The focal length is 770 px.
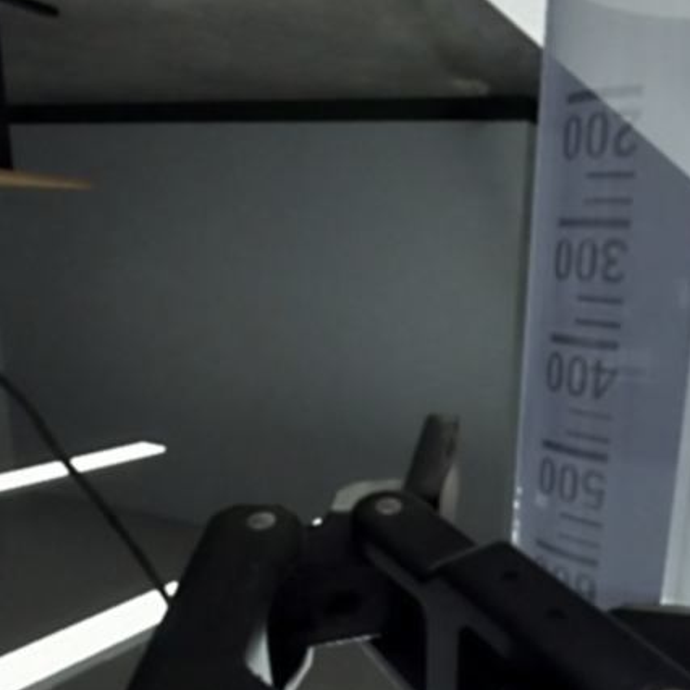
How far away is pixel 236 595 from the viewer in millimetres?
99

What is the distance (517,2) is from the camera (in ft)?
0.970

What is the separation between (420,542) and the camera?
10.8 centimetres

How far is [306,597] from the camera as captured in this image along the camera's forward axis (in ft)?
0.377

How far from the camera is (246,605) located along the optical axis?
9.8 centimetres

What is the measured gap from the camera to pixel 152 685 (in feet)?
0.278

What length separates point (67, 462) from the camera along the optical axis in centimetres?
33.7

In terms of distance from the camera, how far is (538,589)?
8.9 centimetres
